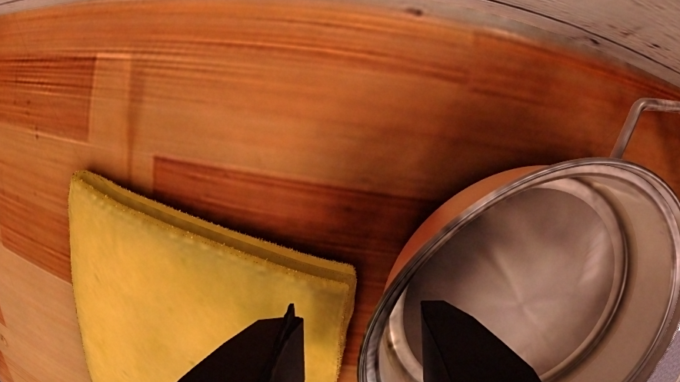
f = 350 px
point (585, 187) sideways distance from gripper ... Right 6.8 cm
point (287, 170) distance (gripper tips) ... 5.1 cm
sideways offset of point (208, 110) from fingertips ... Left 4.4 cm
